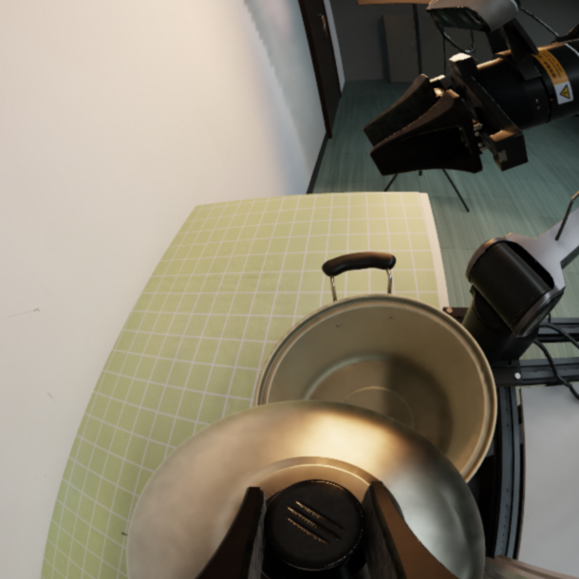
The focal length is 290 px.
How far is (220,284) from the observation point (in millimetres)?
552

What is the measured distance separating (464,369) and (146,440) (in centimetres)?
44.8

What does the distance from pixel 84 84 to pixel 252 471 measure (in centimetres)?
65.1

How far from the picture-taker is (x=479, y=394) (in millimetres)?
223

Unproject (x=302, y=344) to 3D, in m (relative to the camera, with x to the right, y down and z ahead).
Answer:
(0.014, 0.059, 0.312)

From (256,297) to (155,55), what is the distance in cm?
65.8

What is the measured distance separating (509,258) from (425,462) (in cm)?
21.9

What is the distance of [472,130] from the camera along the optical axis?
0.436ft

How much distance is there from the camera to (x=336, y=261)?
31.2 cm

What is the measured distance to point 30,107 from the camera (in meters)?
0.278

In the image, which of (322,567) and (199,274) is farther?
(199,274)

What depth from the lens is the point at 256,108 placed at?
1.094 meters

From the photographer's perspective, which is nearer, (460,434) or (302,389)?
(460,434)

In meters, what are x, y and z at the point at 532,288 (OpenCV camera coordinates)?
(0.227, -0.002, 0.209)

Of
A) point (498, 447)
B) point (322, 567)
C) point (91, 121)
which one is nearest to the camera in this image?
point (322, 567)

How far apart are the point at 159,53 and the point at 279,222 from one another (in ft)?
1.833

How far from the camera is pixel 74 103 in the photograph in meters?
0.360

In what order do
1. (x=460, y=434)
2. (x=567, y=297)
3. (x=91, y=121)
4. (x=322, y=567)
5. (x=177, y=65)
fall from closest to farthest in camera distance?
(x=322, y=567) → (x=460, y=434) → (x=91, y=121) → (x=177, y=65) → (x=567, y=297)

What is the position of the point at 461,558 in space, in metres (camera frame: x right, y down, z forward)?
(0.080, 0.126, 0.078)

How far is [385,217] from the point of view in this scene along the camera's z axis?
56.9 cm

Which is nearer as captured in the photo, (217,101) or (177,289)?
(177,289)

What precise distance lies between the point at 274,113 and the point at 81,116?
1.111 meters

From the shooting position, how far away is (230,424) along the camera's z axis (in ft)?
0.523
